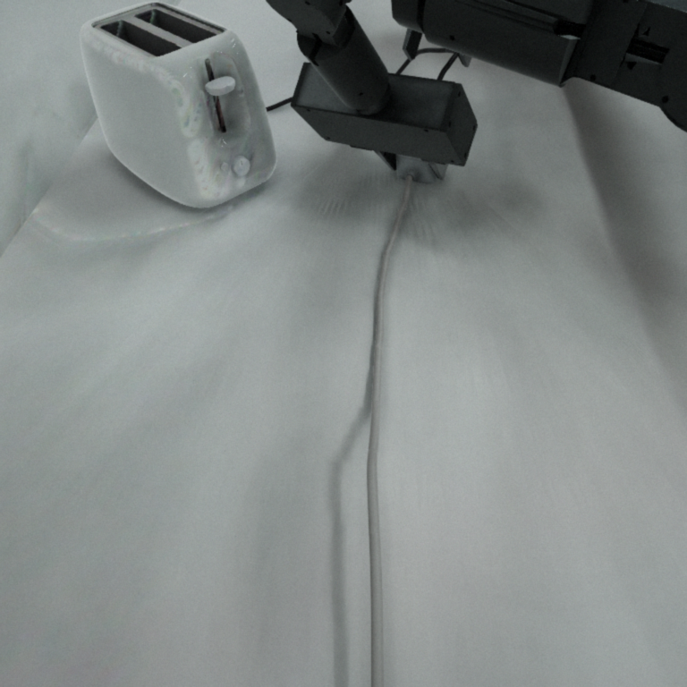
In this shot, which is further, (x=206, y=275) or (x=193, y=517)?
(x=206, y=275)

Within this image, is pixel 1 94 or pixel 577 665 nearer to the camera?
pixel 577 665

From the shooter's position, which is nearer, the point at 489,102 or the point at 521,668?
the point at 521,668

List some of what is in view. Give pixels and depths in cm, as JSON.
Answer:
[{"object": "white toaster", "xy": [182, 141], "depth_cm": 65.2}, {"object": "power strip cord", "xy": [376, 616], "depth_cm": 35.3}]

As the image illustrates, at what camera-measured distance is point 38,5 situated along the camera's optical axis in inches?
31.33

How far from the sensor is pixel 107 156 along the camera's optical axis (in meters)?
0.841

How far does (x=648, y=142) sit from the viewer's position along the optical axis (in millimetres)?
742

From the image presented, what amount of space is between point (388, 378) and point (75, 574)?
0.877ft

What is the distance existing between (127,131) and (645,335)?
1.838 feet

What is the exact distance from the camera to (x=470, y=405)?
1.639ft

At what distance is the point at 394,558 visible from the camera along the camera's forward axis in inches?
16.45

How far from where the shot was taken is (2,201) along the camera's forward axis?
71.7 centimetres

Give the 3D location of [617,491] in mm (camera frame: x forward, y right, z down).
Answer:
(437, 186, 100)

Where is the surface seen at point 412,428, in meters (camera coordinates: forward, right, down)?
(0.490, 0.053, 0.064)

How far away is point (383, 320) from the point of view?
56.7cm

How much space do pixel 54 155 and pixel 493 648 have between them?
2.505 ft

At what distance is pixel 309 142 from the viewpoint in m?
0.816

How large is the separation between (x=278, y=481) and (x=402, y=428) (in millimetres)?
101
